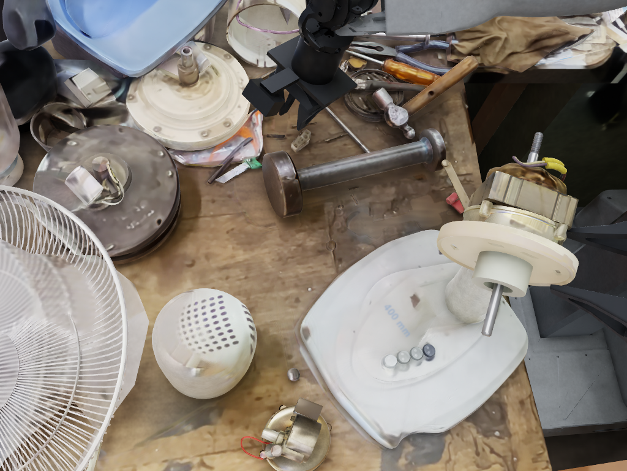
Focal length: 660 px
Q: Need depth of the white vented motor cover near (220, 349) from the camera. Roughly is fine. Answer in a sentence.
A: From the lens, the white vented motor cover near (220, 349) is about 67 cm away.
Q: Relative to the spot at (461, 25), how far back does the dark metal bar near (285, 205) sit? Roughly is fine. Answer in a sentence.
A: The depth gap between the spot at (461, 25) and the farther dark metal bar near (285, 205) is 12 cm.
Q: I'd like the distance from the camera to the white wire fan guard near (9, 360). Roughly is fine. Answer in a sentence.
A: Relative to the camera, the white wire fan guard near (9, 360) sits at a depth of 73 cm.
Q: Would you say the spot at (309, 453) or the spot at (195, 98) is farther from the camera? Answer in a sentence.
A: Checking the spot at (309, 453) against the spot at (195, 98), the farther from the camera turns out to be the spot at (195, 98).
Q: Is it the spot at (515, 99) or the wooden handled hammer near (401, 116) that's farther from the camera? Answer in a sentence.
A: As for the spot at (515, 99) and the wooden handled hammer near (401, 116), the farther away is the spot at (515, 99).
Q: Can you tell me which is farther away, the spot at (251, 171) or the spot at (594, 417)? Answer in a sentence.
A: Comparing the spot at (251, 171) with the spot at (594, 417), the object at greater depth is the spot at (594, 417).
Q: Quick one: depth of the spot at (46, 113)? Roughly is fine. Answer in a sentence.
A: From the lens, the spot at (46, 113) is about 87 cm away.
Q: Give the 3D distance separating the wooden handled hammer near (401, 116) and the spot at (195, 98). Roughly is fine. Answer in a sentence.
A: distance from the wooden handled hammer near (401, 116) to the spot at (195, 98) is roughly 29 cm
